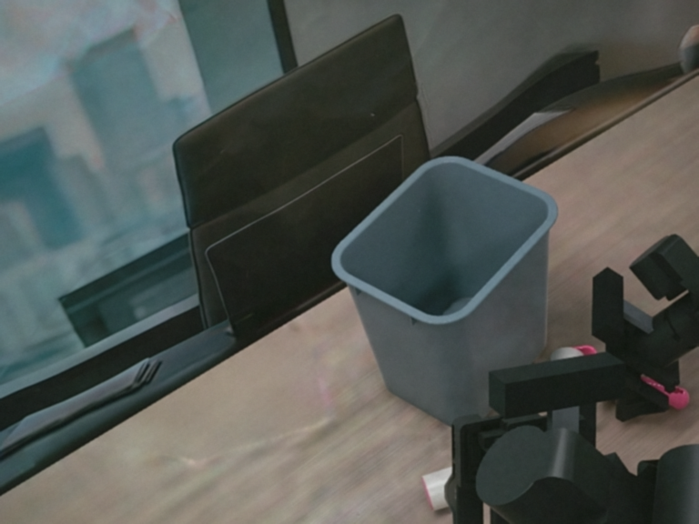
(1) How far off is the grey trash bin located at (454, 250) from whoever took this picture? I need it in metres. Reply in plain English.
Solution: Relative to the camera, the grey trash bin located at (454, 250) sits at a depth of 1.57 m.
(2) How far off is the point at (521, 495) from whoever took this picture? I need it in metres. Reply in plain English.
Solution: Relative to the camera, the point at (521, 495) sits at a depth of 0.70 m.
(3) How far off is the point at (483, 198) from whoever took this picture? I need it in metres. Reply in plain English.
Solution: Relative to the camera, the point at (483, 198) sits at a depth of 1.48 m.
